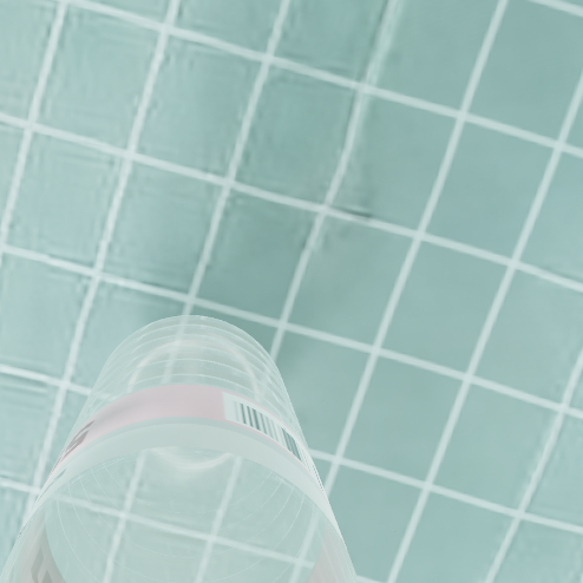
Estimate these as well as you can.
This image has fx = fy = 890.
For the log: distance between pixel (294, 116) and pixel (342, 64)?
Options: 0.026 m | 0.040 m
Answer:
0.026 m
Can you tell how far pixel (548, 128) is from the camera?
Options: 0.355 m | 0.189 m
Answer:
0.355 m
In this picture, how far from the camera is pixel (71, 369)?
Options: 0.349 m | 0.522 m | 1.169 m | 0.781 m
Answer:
0.349 m
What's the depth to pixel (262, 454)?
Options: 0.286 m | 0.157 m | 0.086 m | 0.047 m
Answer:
0.157 m
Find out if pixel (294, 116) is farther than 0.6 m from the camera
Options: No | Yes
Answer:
No
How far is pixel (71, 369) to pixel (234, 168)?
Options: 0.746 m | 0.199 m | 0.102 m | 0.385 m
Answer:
0.102 m
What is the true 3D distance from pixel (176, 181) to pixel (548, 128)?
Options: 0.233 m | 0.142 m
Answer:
0.142 m
